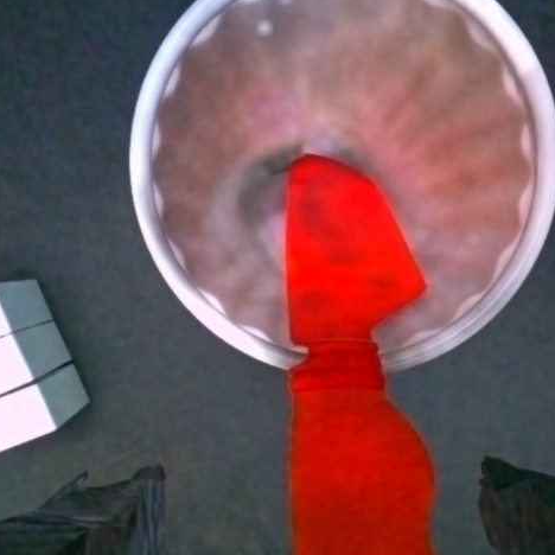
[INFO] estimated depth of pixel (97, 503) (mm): 63
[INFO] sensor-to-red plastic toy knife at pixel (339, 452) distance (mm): 89
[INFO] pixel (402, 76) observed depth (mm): 141
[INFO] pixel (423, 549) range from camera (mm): 74
